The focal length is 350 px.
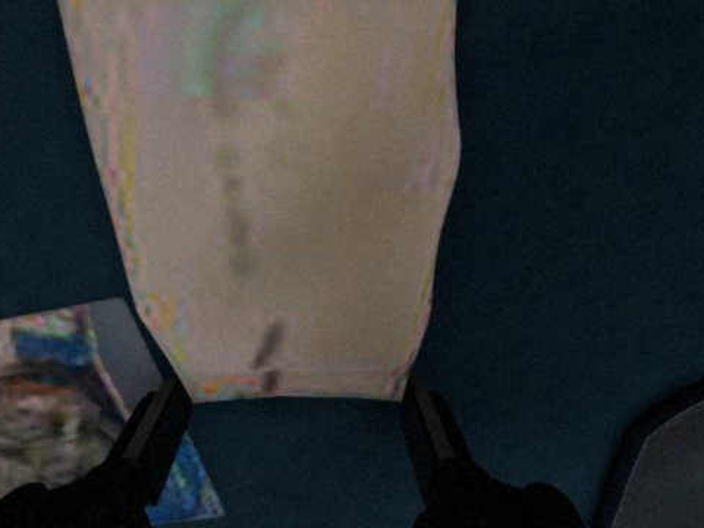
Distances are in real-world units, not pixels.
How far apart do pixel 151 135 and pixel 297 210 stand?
0.041 m

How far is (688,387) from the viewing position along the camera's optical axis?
159mm

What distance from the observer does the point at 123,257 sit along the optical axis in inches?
4.15

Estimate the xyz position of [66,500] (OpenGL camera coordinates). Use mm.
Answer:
(-78, -65, -88)

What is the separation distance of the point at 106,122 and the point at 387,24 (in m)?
0.073

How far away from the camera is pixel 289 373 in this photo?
0.426ft

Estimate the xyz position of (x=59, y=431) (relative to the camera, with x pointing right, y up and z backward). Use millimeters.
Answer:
(-112, -64, -123)

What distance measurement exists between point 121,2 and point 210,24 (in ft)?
0.072

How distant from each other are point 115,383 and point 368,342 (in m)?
0.106

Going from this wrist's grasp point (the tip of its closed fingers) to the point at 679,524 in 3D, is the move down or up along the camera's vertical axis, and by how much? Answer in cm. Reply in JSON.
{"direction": "down", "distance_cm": 7.6}

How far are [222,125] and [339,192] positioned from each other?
3.3cm

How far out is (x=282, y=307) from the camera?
0.334 feet

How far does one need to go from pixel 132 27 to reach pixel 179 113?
0.020 metres

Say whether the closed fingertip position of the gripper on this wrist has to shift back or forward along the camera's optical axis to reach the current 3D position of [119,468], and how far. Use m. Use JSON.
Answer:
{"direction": "back", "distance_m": 0.053}

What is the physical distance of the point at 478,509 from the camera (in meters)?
0.094

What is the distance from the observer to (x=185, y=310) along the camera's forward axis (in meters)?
0.104

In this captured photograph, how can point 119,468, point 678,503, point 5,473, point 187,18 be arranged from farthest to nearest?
point 678,503 > point 5,473 > point 119,468 > point 187,18

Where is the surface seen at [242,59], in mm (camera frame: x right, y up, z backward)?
(-24, 45, -76)

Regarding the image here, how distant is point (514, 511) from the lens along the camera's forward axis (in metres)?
0.100

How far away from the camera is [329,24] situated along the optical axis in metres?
0.075

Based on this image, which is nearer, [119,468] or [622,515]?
[119,468]

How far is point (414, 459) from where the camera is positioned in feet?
0.416

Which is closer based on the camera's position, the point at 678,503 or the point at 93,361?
the point at 93,361

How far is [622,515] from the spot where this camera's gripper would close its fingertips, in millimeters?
173

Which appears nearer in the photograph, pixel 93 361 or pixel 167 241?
pixel 167 241

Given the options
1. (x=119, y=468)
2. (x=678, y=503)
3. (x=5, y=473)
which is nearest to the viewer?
(x=119, y=468)

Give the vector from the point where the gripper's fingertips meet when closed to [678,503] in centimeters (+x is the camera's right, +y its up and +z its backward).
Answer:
(17.6, -6.3, -3.9)
